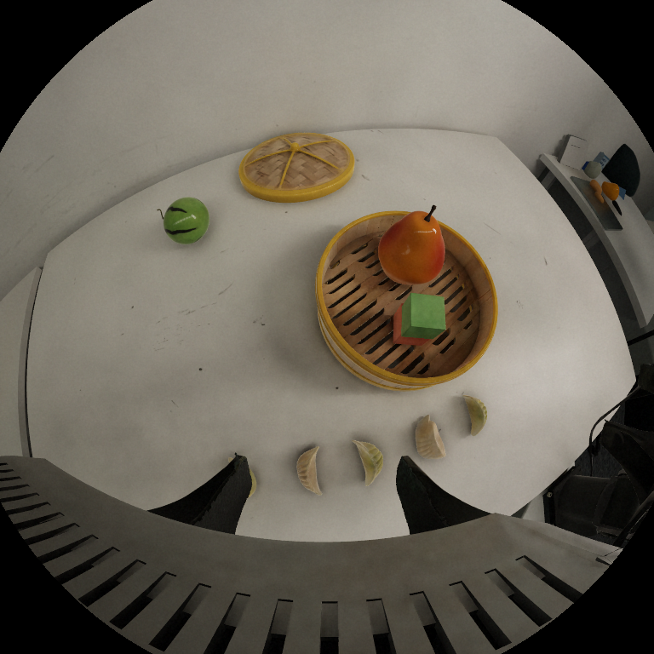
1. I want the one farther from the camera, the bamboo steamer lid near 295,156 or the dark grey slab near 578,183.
The dark grey slab
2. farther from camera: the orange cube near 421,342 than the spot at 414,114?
No
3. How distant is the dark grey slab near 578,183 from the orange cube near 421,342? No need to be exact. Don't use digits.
One hundred centimetres
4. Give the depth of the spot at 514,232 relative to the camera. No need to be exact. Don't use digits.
Thirty-eight centimetres
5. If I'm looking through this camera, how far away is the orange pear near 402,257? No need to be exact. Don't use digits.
Twenty-five centimetres
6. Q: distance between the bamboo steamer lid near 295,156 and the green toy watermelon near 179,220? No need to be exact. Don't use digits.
Twenty-three centimetres
